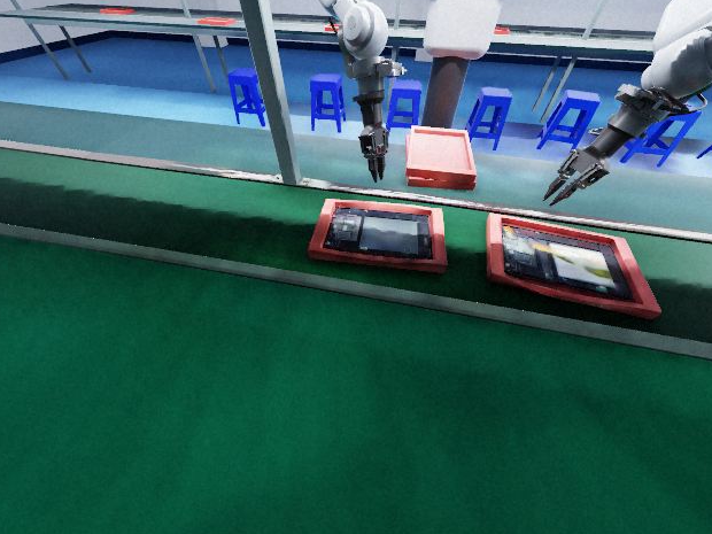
Query: Identify the one closer to the camera: the spot at [455, 213] or the grey metal post at [260, 17]. Answer in a sentence.
Result: The grey metal post at [260, 17] is closer.
Query: Identify the one closer to the camera: the red tray at [636, 280] or the spot at [649, 384]. Answer in a sentence.
Result: The spot at [649, 384] is closer.
Query: Identify the one closer to the camera: the spot at [449, 285] or the spot at [177, 459]. Answer in a sentence.
Result: The spot at [177, 459] is closer.
Query: Identify the one closer to the camera: the open tablet at [585, 256] or the spot at [288, 356]. Answer in a sentence.
Result: The spot at [288, 356] is closer.
Query: If I'm looking through this camera, how far away is the spot at [456, 224]? Tell me briefly.
Result: Around 73.5 cm.
Query: Judging from the image, how far is the red tray at [636, 280] from the spot at [449, 285]? Tell me briefly.
Result: Roughly 40.4 cm.
Query: The spot at [456, 180] — depth? Answer in a sentence.
Result: The spot at [456, 180] sits about 81.3 cm away.
